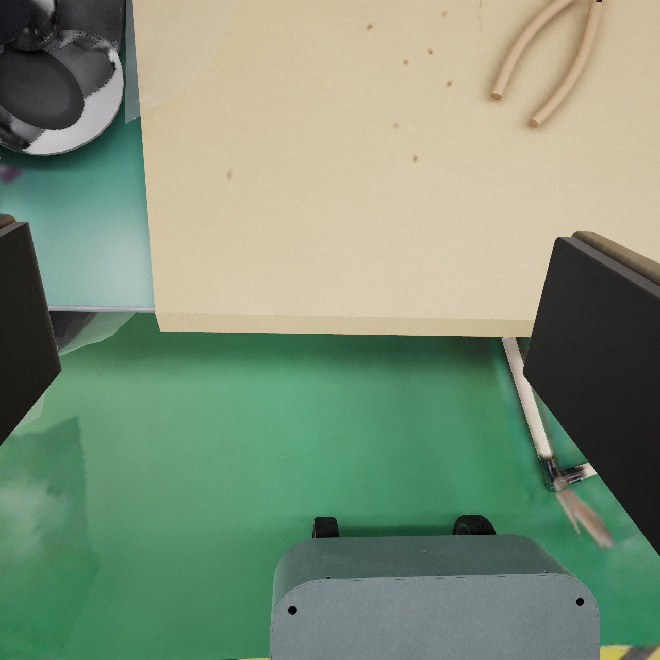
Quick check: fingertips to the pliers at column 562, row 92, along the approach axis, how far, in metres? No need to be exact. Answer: 0.24 metres in the pointing direction.
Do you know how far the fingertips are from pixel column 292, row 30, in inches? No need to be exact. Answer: roughly 11 inches
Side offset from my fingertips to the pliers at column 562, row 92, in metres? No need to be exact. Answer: About 0.16 metres to the right.
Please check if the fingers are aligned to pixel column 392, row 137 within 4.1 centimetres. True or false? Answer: False
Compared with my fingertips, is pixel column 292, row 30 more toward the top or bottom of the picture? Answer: Pixel column 292, row 30 is closer to the top edge than the fingertips.
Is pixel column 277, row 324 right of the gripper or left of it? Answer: Left, judging by the image.
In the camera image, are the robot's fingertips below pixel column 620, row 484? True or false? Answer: False.
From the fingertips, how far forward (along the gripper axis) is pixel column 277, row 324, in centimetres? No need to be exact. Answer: Pixel column 277, row 324: 20 centimetres.
